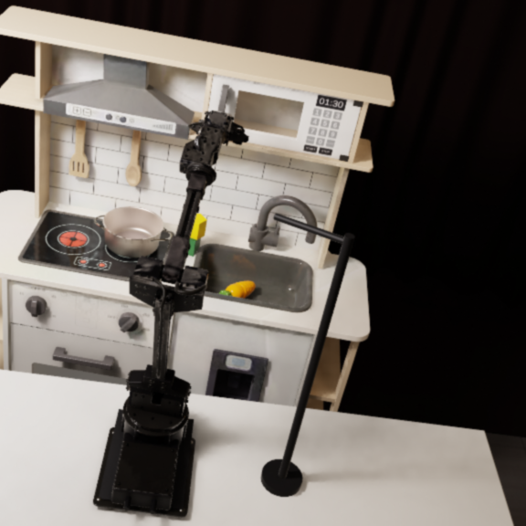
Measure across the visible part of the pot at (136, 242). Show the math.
Real size: about 12.5 cm
Opposite edges: (106, 244), (160, 217)
Size in pixels = sqrt((160 - 106)^2 + (244 - 217)^2) = 60 px
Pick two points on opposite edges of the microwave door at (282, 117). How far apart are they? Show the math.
Real size: about 27.2 cm
Opposite edges: (209, 104), (355, 131)
Size in pixels = sqrt((355 - 209)^2 + (131 - 104)^2) = 148 px
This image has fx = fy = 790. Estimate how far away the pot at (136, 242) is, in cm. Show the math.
Distance from the camera = focal length * real size / size in pixels = 790 * 12.5 / 60 = 164.6 cm
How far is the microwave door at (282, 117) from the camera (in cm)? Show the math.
Distance from the camera = focal length * real size / size in pixels = 790 * 27.2 / 148 = 145.2 cm
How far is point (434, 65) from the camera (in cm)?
223.6
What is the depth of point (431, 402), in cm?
220.0
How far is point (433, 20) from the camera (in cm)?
219.2
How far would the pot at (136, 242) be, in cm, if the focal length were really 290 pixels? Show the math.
Distance from the camera = focal length * real size / size in pixels = 290 * 12.5 / 60 = 60.4 cm
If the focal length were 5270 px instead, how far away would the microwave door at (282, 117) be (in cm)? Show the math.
Distance from the camera = focal length * real size / size in pixels = 5270 * 27.2 / 148 = 968.5 cm
